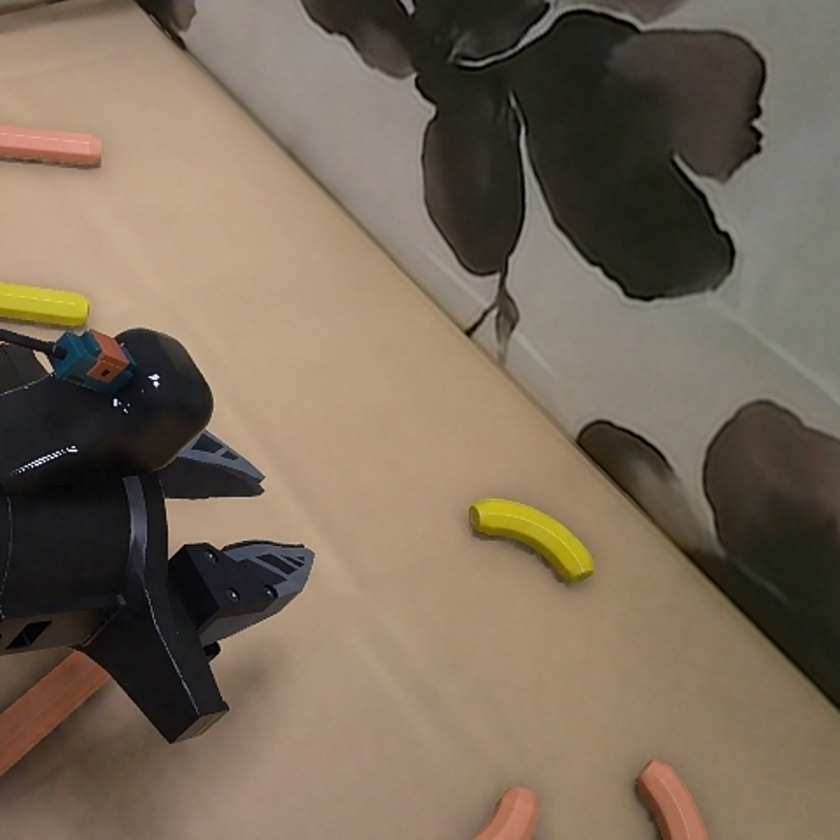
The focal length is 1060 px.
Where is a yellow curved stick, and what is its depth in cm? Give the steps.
Pixel: (541, 539)
Opposite edges: (475, 502), (593, 567)
Span in the image = sqrt((593 - 475)^2 + (567 - 502)^2) = 135 px
Physical span ≈ 6.5 cm
Depth = focal length * physical span / span in the image = 1060 * 6.5 / 135 = 51.0 cm
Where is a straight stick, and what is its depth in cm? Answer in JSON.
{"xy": [4, 142], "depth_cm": 61.5}
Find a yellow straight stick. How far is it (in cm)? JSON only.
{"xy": [30, 303], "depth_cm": 54.8}
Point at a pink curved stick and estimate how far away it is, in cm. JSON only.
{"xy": [667, 797], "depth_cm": 46.0}
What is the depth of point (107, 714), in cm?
44.7
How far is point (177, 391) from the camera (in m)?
0.28
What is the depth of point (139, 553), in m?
0.31
